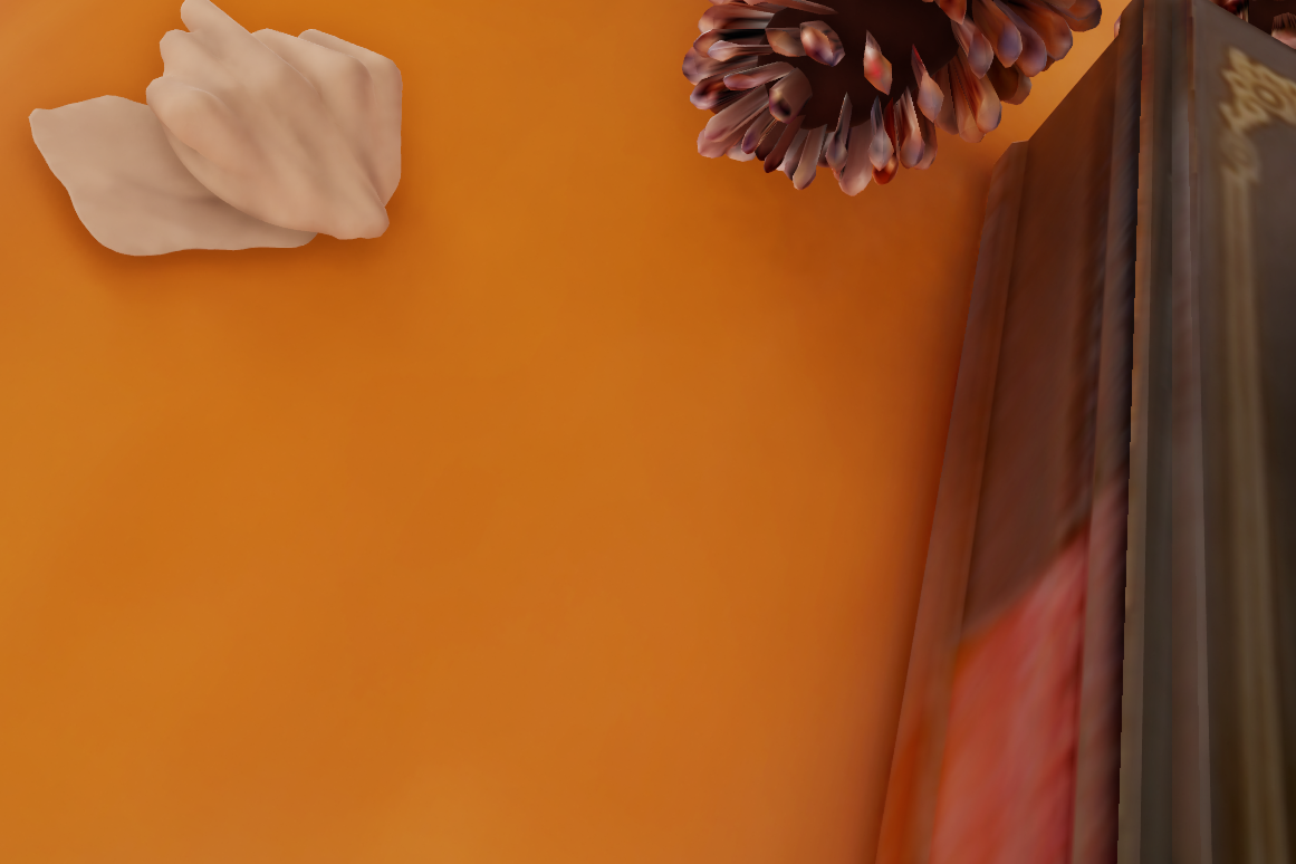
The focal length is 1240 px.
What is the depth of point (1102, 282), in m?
0.238
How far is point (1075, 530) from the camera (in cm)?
20.0
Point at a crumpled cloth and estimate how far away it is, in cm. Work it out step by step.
Location: (223, 99)
Edge pixels: (32, 133), (401, 112)
Span in pixels = √((401 − 32)² + (133 − 112)²) = 370 px
True span ≈ 6.7 cm
Distance from the camera = focal length × true span / span in pixels = 1240 × 6.7 / 370 = 22.5 cm
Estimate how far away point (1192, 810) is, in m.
0.148
